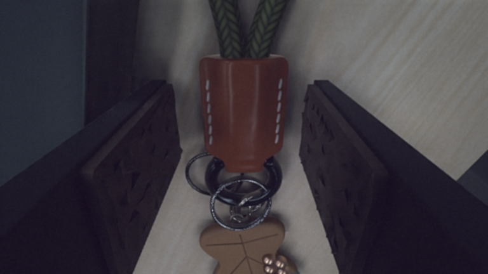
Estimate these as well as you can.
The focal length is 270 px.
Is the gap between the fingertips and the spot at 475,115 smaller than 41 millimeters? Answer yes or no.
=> No.
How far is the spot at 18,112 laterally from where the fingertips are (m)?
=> Left 0.074 meters.
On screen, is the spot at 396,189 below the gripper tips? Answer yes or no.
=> Yes.
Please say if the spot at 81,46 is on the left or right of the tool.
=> Left.
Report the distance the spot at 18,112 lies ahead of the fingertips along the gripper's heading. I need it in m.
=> 0.007 meters.
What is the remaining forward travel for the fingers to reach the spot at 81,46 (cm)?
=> 0.7 centimeters.
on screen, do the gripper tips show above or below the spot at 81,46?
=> Below.
